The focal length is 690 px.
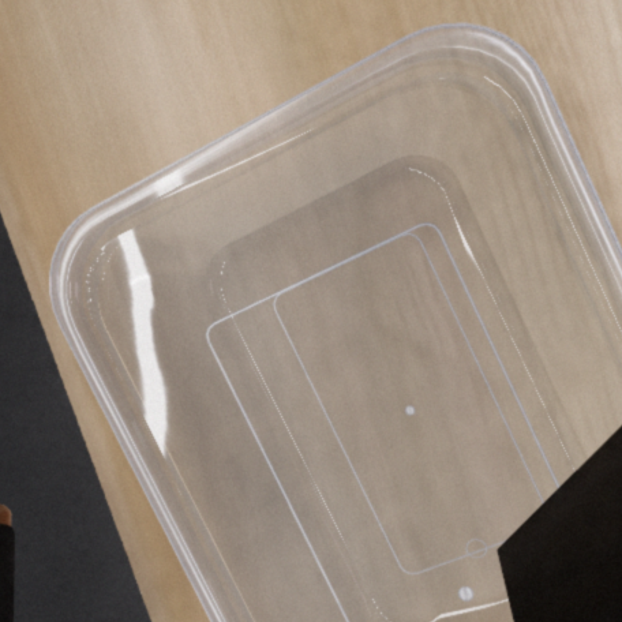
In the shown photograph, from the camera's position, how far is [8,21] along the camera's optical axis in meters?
0.210

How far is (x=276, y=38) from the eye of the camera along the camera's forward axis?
201 mm

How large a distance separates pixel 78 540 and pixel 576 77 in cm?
42.2

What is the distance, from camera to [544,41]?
0.634 ft

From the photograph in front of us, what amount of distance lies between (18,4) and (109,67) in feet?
0.114

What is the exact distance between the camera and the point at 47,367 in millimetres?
451

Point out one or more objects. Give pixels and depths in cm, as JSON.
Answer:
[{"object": "clear plastic container", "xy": [176, 191], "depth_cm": 15.0}]

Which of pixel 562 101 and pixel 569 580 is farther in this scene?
pixel 562 101

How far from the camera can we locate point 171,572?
0.230 meters

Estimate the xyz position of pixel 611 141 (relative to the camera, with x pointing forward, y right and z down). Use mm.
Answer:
(195, 82, -47)

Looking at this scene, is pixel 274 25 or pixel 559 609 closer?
pixel 559 609

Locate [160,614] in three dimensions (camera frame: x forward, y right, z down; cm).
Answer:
(23.3, -5.2, 10.4)

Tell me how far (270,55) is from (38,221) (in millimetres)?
90

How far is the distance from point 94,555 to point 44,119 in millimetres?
348

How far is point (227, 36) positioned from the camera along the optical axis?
0.203 m

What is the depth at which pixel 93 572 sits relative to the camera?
1.539 feet

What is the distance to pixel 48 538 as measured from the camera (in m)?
0.470
